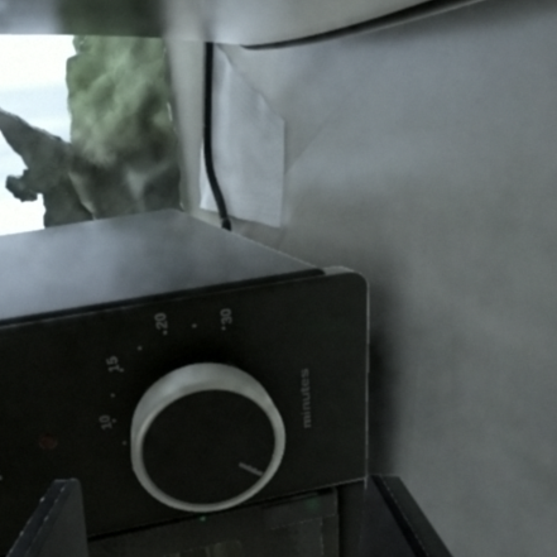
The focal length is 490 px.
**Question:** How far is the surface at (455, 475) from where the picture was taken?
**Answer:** Estimated at 13.8 centimetres.

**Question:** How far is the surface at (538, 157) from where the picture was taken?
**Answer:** Estimated at 10.7 centimetres.

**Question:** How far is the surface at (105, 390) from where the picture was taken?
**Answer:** Estimated at 12.8 centimetres.

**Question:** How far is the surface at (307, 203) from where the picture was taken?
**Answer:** Estimated at 20.5 centimetres.

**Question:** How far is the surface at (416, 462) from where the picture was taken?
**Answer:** Estimated at 15.5 centimetres.

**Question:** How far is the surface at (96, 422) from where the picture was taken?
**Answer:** Estimated at 12.9 centimetres.

